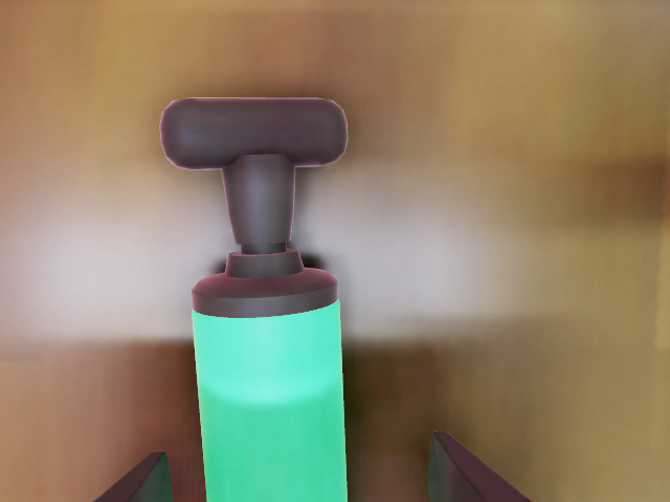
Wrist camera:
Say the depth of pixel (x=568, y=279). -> approximately 4.9 in
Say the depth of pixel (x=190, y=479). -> approximately 4.9 in
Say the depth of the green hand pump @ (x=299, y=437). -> approximately 3.7 in
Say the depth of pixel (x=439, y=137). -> approximately 4.7 in
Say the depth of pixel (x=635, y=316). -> approximately 5.0 in
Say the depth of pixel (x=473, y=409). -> approximately 5.0 in
